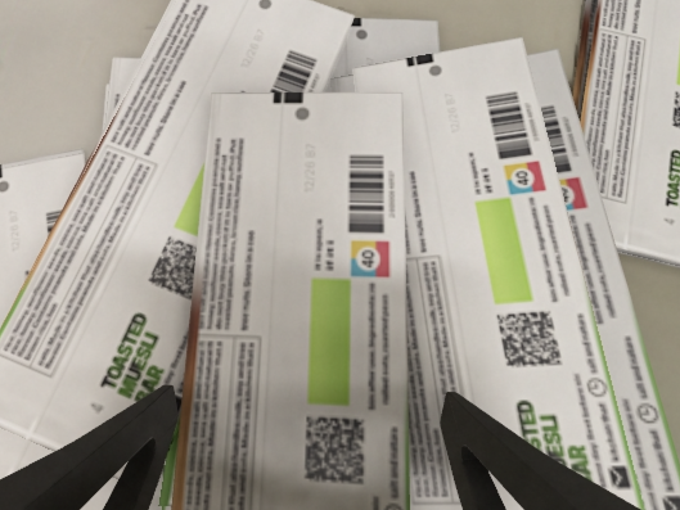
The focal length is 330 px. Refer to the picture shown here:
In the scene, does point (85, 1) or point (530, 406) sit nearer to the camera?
point (530, 406)

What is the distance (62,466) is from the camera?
58mm

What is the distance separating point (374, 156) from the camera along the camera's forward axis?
12.8 centimetres

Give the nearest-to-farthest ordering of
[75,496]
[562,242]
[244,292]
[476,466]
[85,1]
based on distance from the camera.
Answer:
1. [75,496]
2. [476,466]
3. [244,292]
4. [562,242]
5. [85,1]

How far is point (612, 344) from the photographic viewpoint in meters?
0.129

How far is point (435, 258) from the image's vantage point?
13.9 centimetres

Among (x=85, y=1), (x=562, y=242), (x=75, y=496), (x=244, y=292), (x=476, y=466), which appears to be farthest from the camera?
(x=85, y=1)

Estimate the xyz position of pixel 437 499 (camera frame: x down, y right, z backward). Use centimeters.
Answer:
(8.8, 3.5, -12.2)

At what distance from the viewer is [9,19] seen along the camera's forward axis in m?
0.160

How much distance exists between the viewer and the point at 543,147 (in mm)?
146

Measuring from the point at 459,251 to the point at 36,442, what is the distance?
0.576ft

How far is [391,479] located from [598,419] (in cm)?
7.8

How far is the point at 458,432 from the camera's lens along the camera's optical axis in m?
0.097

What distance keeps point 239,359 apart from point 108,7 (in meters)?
0.200

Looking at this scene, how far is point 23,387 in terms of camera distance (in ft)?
0.367

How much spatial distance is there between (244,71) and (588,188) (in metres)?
0.151

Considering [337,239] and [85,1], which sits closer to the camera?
[337,239]

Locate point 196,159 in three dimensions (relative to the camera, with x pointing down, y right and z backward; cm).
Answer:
(-4.0, -6.0, -13.1)

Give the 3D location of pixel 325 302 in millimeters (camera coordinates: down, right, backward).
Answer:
(17, -6, -118)

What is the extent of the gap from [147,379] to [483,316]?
0.131 meters

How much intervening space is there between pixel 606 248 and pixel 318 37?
14.7 cm

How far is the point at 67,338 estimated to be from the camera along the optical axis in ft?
0.380
